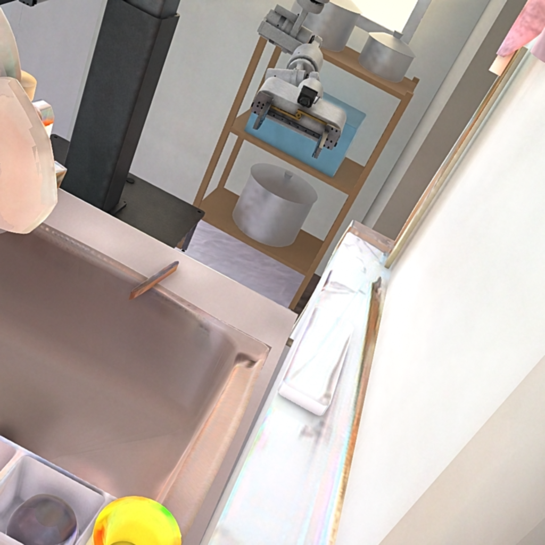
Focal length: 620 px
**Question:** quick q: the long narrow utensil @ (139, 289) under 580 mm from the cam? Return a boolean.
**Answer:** false

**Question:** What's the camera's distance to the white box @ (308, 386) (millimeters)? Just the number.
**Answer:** 638

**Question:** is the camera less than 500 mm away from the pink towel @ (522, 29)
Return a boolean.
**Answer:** false

